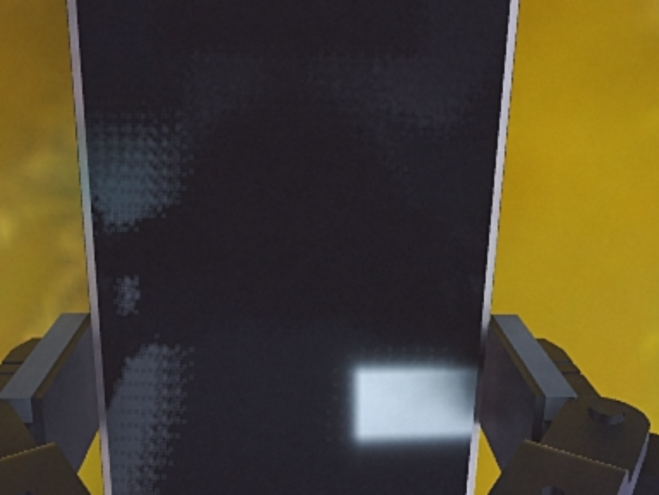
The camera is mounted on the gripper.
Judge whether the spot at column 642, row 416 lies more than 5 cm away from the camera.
yes
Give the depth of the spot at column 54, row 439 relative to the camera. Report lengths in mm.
I'd estimate 117 mm.
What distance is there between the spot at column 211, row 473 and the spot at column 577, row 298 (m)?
~0.113 m
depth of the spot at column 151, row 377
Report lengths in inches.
I'd say 5.5 in.
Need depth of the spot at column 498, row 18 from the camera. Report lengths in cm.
Maybe 12.4 cm.
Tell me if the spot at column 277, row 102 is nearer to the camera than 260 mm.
yes
